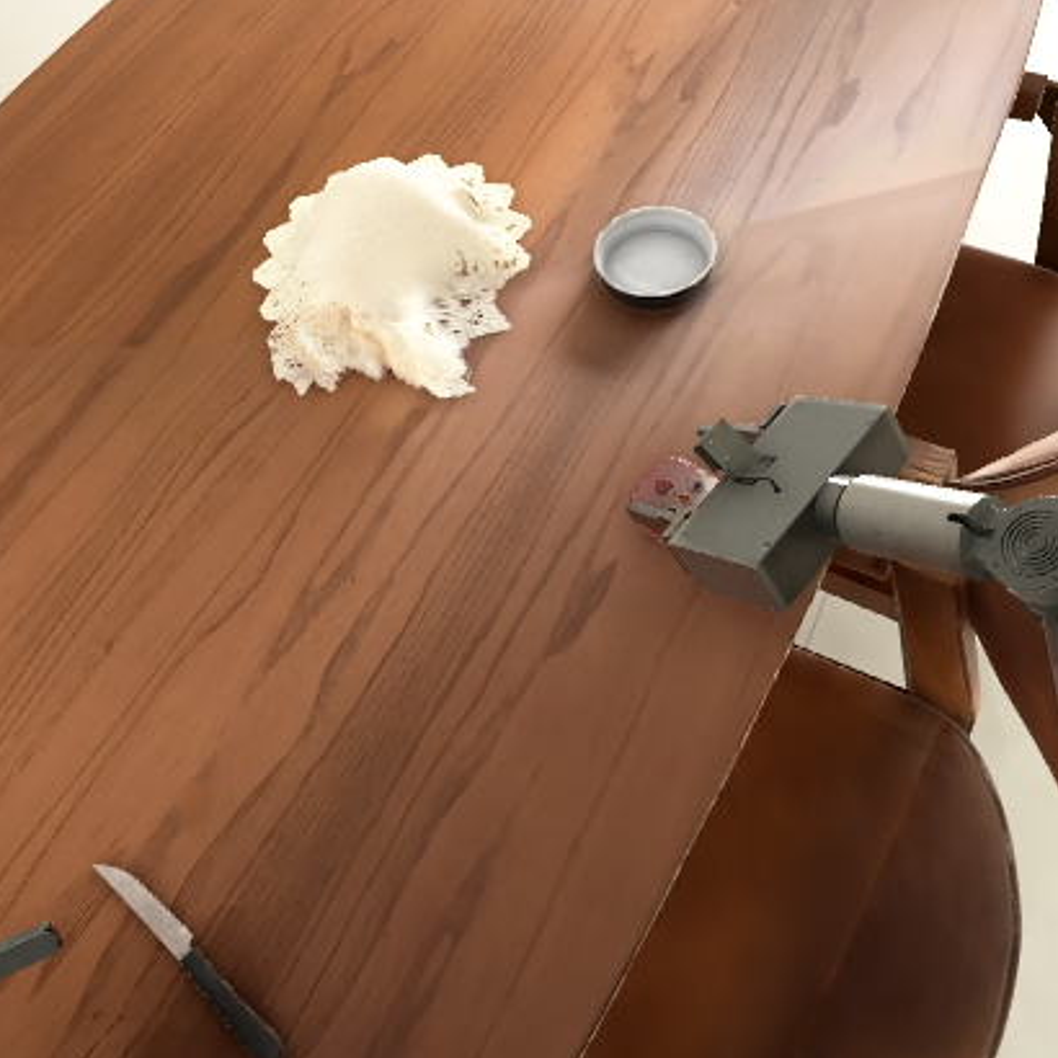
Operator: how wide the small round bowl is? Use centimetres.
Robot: 11.2
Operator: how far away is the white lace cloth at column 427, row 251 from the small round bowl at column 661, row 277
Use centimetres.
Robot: 21.7
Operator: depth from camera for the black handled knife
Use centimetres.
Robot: 70.3
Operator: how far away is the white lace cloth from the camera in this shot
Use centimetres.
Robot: 102.2
